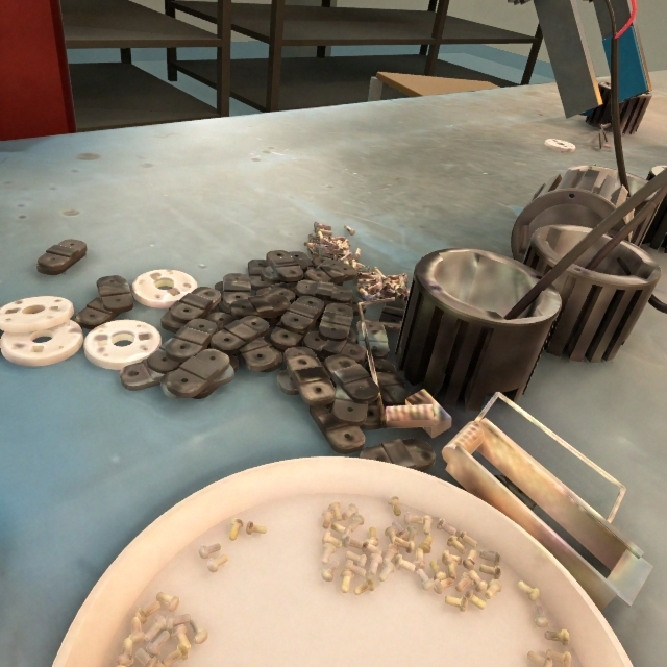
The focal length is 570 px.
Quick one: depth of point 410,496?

approximately 158 millimeters

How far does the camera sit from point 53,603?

approximately 127 millimeters

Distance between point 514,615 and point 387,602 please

approximately 31 millimeters

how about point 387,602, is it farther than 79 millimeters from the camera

yes

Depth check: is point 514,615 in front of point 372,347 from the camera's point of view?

yes

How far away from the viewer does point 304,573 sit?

approximately 139 millimeters

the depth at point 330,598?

approximately 134 millimeters

